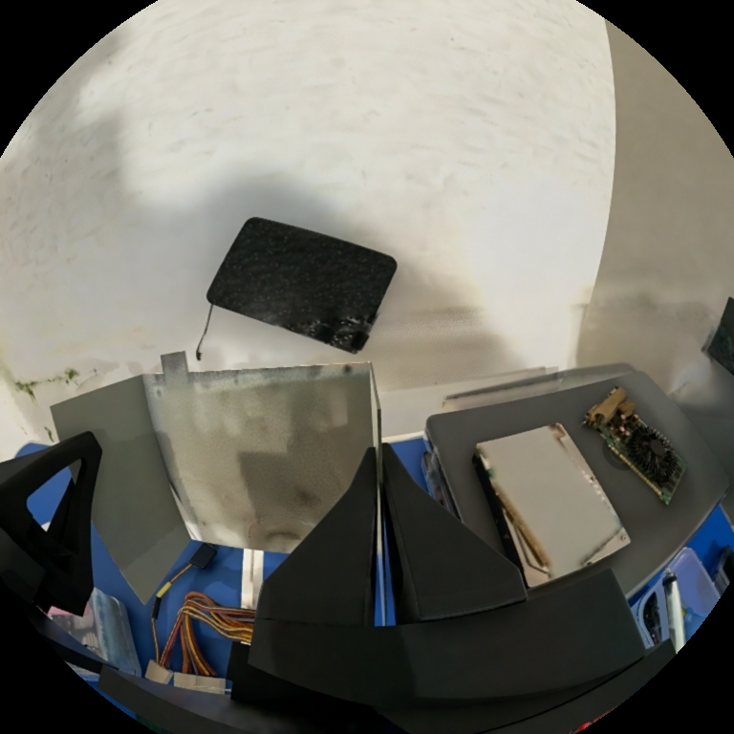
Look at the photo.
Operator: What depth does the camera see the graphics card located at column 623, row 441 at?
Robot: About 9.1 inches.
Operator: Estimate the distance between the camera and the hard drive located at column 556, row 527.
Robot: About 6.4 inches.
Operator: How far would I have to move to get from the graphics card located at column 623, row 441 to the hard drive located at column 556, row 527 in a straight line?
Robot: About 6.6 inches.
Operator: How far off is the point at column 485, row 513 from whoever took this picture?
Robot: About 8.1 inches.
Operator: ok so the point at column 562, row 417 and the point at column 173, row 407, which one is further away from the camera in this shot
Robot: The point at column 562, row 417.
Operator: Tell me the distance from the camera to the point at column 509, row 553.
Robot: About 6.6 inches.
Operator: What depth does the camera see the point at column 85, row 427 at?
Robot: About 3.8 inches.
